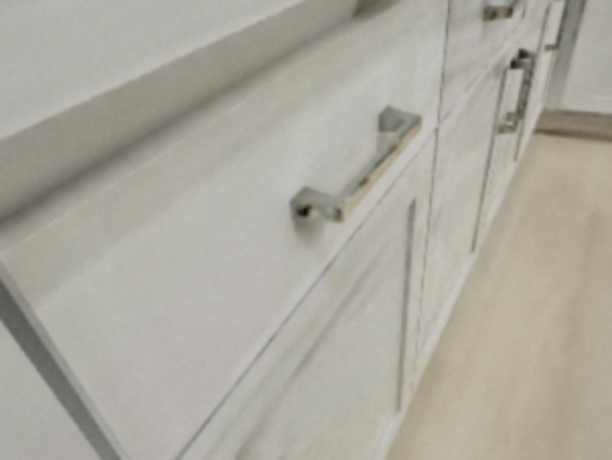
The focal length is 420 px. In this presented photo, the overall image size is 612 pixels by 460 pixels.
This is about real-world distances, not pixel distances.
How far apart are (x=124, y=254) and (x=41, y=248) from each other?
0.035 meters

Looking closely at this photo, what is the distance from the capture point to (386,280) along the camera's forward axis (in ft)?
1.723

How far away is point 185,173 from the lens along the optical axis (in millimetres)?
175

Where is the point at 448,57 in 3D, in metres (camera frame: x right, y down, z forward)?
(0.151, -0.191, 0.482)

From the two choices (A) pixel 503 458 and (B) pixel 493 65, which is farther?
(A) pixel 503 458

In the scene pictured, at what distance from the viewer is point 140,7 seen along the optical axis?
0.118 metres

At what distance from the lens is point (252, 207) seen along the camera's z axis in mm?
227

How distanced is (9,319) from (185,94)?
120 mm

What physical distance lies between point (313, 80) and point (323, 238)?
118 mm

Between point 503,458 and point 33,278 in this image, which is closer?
point 33,278

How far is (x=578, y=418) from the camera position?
0.990 metres

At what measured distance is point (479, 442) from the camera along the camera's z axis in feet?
3.129

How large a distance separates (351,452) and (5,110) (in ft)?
2.020

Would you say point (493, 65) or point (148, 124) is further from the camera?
point (493, 65)

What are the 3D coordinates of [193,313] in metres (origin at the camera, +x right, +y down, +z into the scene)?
(-0.057, 0.041, 0.207)

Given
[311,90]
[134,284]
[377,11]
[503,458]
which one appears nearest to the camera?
[134,284]

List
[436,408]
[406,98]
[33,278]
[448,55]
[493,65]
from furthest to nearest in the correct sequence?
1. [436,408]
2. [493,65]
3. [448,55]
4. [406,98]
5. [33,278]

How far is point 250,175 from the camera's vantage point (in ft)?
0.713

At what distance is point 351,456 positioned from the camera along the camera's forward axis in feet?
1.987

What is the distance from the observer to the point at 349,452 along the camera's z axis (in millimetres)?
590

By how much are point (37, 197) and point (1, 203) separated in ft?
0.042

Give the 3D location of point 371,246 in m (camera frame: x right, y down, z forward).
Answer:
(0.059, 0.014, 0.421)

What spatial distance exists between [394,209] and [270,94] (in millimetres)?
265
